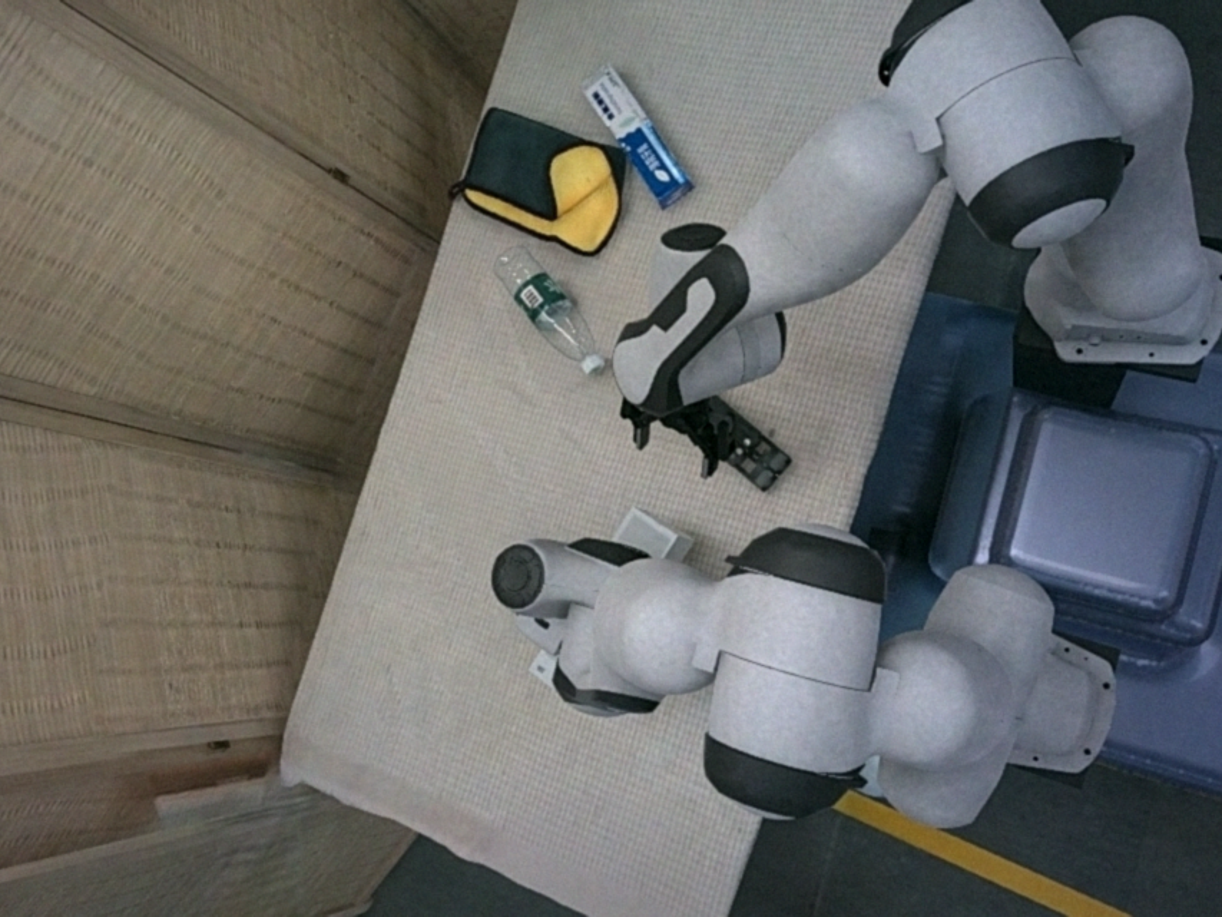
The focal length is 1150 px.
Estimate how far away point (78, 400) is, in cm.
163.4
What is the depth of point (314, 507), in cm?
214.2
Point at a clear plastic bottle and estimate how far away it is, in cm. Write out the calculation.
Position in the image: (569, 334)
Edge pixels: (502, 253), (589, 358)
Span in the image = sqrt((589 - 502)**2 + (358 - 253)**2) = 136 px
Physical span ~ 20.6 cm
Depth = focal length * physical span / span in the image = 1150 * 20.6 / 136 = 174.2 cm
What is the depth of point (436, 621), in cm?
171.4
